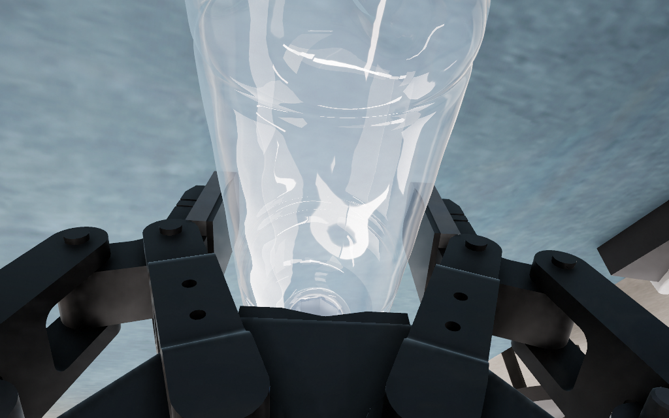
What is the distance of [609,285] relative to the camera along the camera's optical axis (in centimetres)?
10.2

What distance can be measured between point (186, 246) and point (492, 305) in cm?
6.3

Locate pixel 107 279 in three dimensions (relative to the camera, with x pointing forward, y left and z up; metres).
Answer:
(0.104, 0.048, -0.015)

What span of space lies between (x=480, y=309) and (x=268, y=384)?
40 millimetres

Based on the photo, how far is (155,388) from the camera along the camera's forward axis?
0.071m

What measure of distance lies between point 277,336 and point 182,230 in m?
0.042

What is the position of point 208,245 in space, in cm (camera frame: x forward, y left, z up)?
(12.1, 3.1, -0.9)

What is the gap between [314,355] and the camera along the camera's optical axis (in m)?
0.079

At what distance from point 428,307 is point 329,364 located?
1.9cm

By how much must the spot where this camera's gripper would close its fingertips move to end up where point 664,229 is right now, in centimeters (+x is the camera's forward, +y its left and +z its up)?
(12.2, -18.8, -1.1)

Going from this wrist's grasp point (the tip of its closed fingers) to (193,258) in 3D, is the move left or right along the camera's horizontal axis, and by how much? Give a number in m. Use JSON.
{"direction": "left", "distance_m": 0.022}

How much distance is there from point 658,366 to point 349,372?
50 mm

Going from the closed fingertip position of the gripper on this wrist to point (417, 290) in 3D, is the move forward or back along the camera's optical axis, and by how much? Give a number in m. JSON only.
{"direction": "back", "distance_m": 0.019}

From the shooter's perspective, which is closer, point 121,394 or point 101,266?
point 121,394

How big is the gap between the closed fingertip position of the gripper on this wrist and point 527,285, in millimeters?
67

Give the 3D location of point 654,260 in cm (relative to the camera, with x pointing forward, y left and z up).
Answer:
(29.2, -18.9, -3.0)

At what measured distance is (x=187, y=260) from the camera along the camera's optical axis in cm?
9.1

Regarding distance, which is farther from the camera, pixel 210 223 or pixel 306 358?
pixel 210 223

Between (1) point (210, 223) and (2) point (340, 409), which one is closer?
(2) point (340, 409)

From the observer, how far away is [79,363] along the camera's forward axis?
0.101 metres

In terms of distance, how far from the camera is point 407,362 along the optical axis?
66 mm

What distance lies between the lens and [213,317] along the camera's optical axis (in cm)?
7.6

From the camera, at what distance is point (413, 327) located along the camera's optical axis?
0.254 feet

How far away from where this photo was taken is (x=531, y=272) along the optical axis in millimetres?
111
